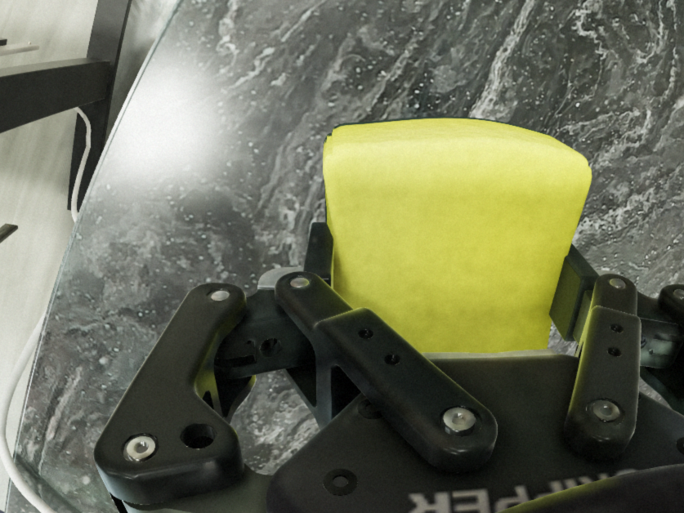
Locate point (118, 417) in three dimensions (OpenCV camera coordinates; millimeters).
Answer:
(-37, 27, 75)

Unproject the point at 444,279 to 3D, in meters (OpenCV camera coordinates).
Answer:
(0.030, 0.007, 0.141)

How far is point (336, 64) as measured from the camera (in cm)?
20.1

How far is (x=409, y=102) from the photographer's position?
0.210 metres

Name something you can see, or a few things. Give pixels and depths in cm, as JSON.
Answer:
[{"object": "white power cable", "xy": [22, 484], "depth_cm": 27.9}]

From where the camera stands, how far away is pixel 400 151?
0.125 meters

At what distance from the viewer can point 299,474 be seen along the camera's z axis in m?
0.070

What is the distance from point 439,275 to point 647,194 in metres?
0.172

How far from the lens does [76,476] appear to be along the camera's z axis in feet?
0.968

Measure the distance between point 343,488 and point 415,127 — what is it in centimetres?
9.9

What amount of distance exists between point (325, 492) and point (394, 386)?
0.068 ft

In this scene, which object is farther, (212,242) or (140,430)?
(212,242)

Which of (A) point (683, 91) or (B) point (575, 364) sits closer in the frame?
(B) point (575, 364)

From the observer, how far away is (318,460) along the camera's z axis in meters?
0.073

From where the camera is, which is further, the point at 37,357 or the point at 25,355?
the point at 25,355

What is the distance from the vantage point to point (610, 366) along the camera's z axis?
3.18 inches

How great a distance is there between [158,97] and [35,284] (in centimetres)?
122.5

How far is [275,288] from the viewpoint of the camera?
11.5 cm
